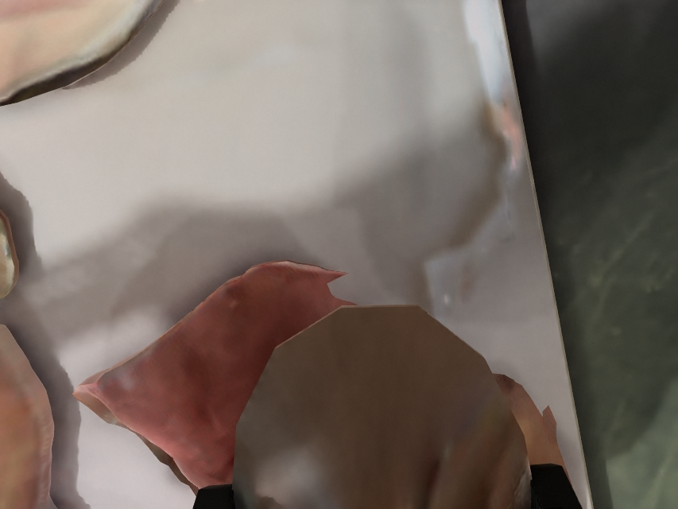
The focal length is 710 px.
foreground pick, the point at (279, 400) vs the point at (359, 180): The point at (279, 400).
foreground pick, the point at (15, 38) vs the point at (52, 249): The point at (15, 38).
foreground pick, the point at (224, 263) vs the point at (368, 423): The point at (368, 423).
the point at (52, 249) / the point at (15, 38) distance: 6.5 centimetres.
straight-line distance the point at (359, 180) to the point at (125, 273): 7.6 centimetres.
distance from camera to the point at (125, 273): 21.5 centimetres.
